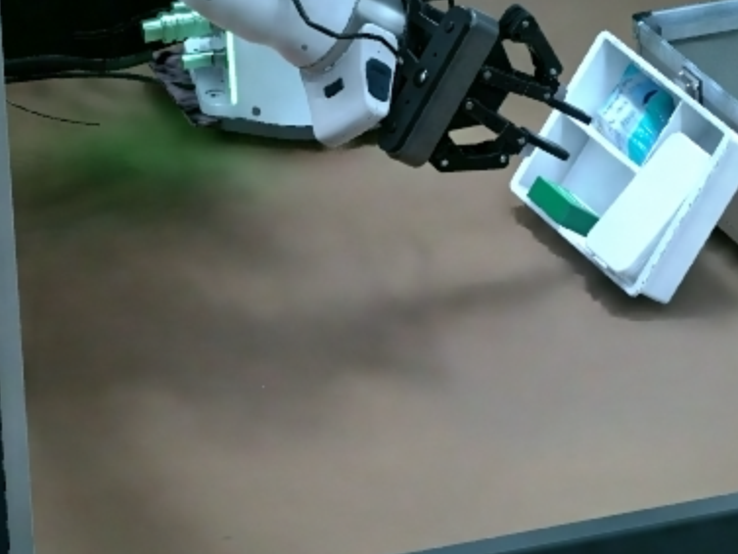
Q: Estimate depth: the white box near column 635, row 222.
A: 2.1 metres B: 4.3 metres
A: B
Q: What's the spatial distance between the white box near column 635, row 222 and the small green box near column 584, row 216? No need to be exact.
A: 0.1 metres
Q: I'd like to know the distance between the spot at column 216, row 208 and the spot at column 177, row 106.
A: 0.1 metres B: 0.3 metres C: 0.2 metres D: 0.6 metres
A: C
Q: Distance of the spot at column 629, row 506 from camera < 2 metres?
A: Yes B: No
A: B
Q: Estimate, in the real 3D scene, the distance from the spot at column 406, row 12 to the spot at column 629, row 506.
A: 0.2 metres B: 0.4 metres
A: B
